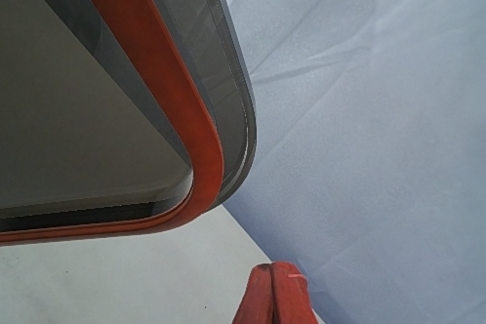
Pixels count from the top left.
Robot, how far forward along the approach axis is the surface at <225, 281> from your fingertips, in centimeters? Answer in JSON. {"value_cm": 27.2}
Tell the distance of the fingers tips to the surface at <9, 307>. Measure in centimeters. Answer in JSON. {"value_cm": 32.9}
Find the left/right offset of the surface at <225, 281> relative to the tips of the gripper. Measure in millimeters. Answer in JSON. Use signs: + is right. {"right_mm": -76}
